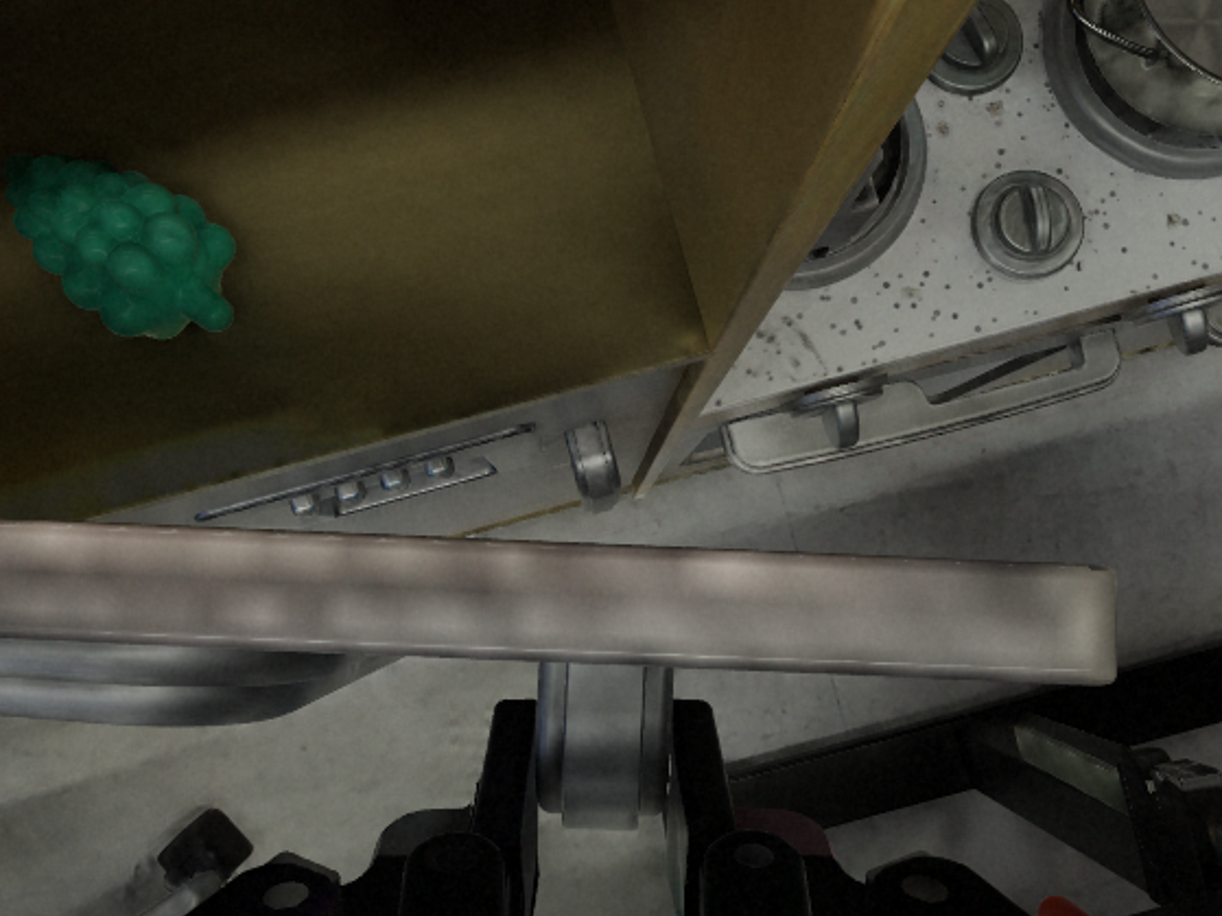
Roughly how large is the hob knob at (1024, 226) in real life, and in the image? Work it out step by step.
Actual span ≈ 3.5 cm
Edges: (1005, 246), (1057, 194)
Span in pixels = sqrt((1057 - 1005)^2 + (246 - 194)^2) = 74 px
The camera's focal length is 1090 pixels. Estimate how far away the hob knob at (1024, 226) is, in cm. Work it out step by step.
Distance from the camera = focal length * actual span / span in pixels = 1090 * 3.5 / 74 = 51.6 cm
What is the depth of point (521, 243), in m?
0.332
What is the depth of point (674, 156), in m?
0.302
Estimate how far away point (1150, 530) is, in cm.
107.6
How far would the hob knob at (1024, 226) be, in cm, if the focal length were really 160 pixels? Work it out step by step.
Distance from the camera = focal length * actual span / span in pixels = 160 * 3.5 / 74 = 7.6 cm
